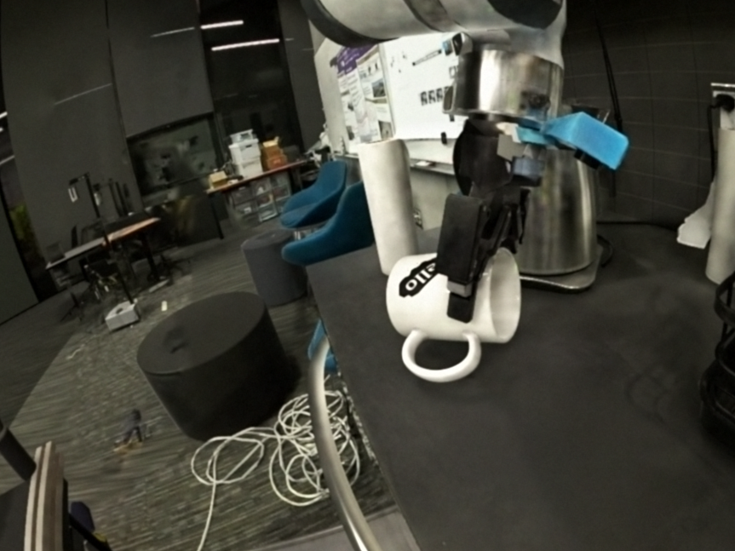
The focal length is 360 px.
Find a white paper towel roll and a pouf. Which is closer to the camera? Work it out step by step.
White paper towel roll: pixel (394, 240), depth ≈ 54.0 cm
Pouf: pixel (237, 381), depth ≈ 133.4 cm
Compare the depths: 54.0 < 133.4
Answer: white paper towel roll
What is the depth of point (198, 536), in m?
0.900
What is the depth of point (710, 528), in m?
0.129
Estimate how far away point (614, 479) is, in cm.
19.5
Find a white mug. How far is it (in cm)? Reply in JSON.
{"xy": [408, 294], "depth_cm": 32.9}
